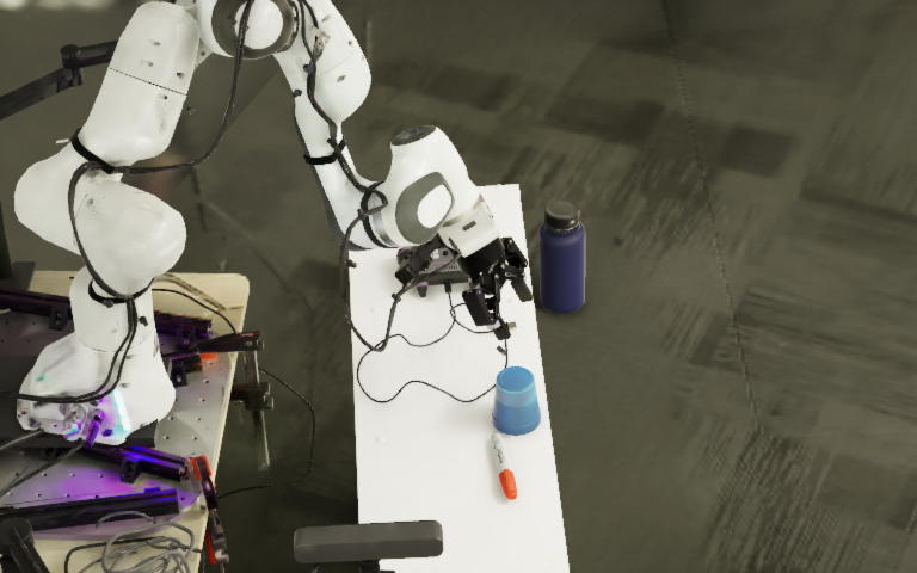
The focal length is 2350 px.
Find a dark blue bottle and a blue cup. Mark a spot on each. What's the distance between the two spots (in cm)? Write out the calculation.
Dark blue bottle: at (565, 254), depth: about 456.3 cm
Blue cup: at (506, 410), depth: about 350.5 cm
Gap across the image: about 28.1 cm
Depth gap = 456.3 - 350.5 = 105.8 cm
Total distance = sqrt(gap across the image^2 + depth gap^2) = sqrt(28.1^2 + 105.8^2) = 109.5 cm
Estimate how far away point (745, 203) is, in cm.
491.7
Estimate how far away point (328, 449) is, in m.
4.39
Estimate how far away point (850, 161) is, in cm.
501.4
